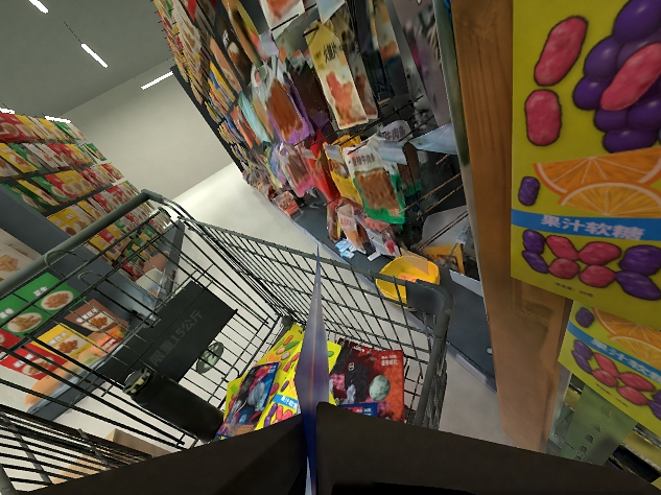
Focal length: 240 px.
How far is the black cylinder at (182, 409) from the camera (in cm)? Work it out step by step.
Actual size ~ 16.7 cm
Edges: (156, 393), (217, 431)
Apparent size = sqrt((217 - 156)**2 + (431 - 393)**2) = 72 px
Distance = focal length * actual size / apparent size = 240 * 16.7 / 72 = 55.7 cm
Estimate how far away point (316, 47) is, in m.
0.643
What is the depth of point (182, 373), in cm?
59.6
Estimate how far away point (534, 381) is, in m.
0.377
